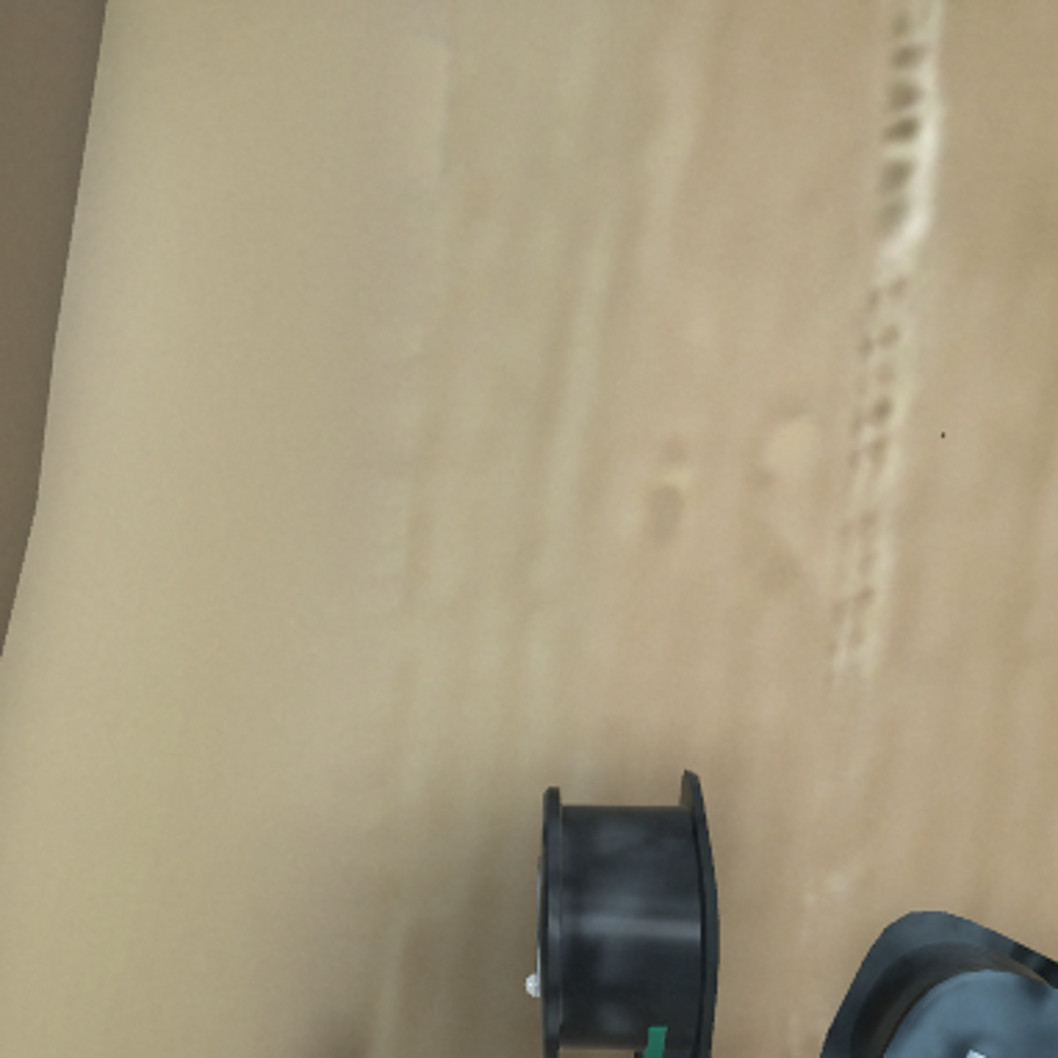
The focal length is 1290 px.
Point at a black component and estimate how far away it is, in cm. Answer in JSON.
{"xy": [643, 962], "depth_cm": 15.6}
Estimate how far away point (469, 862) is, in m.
0.186
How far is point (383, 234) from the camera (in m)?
0.182
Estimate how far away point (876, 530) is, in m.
0.183
